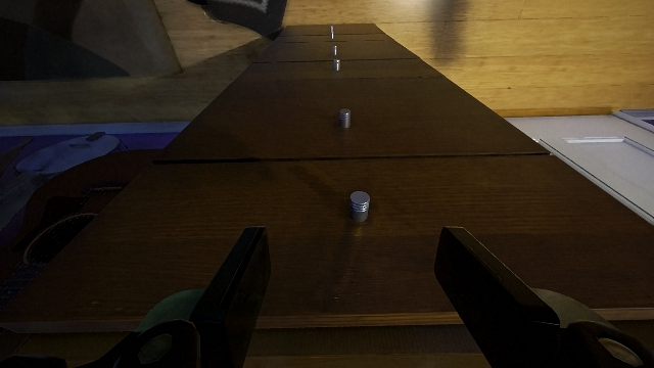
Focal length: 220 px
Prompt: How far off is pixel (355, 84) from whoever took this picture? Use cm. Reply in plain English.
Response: The range from the camera to pixel (355, 84) is 34.7 cm.

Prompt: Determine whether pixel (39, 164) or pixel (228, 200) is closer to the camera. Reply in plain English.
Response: When pixel (39, 164) and pixel (228, 200) are compared by distance to the camera, the closer is pixel (228, 200).

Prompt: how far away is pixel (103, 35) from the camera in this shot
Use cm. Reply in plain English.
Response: In camera coordinates, pixel (103, 35) has a depth of 93.4 cm.

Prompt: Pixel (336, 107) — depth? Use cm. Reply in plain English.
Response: From the viewpoint of this photo, pixel (336, 107) is 27.9 cm away.

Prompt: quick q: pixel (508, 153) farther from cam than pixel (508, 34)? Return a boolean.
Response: False

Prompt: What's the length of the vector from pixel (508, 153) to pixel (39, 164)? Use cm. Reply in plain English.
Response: A string stretched from pixel (508, 153) to pixel (39, 164) would measure 124.8 cm.

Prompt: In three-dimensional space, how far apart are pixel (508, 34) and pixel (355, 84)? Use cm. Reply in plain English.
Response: A string stretched from pixel (508, 34) to pixel (355, 84) would measure 106.5 cm.

